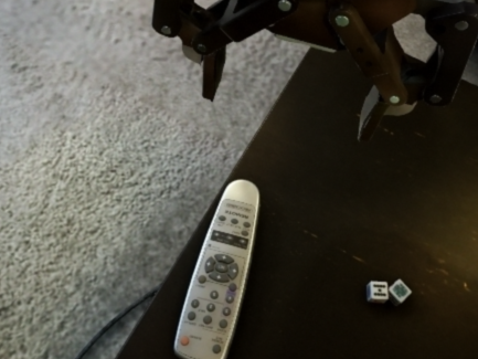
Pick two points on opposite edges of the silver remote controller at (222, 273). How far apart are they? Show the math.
True size ≈ 4.8 cm
Opposite edges: (195, 266), (247, 280)
Size in the image = √((247 − 195)² + (280 − 266)²) = 54 px
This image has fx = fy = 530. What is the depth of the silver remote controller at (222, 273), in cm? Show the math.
Depth = focal length × true size / size in the image = 530 × 4.8 / 54 = 47.1 cm
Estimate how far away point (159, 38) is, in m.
1.125
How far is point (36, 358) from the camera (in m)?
0.796
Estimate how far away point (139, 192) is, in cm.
94.5
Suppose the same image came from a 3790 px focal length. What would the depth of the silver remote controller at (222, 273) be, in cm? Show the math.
Depth = focal length × true size / size in the image = 3790 × 4.8 / 54 = 336.9 cm
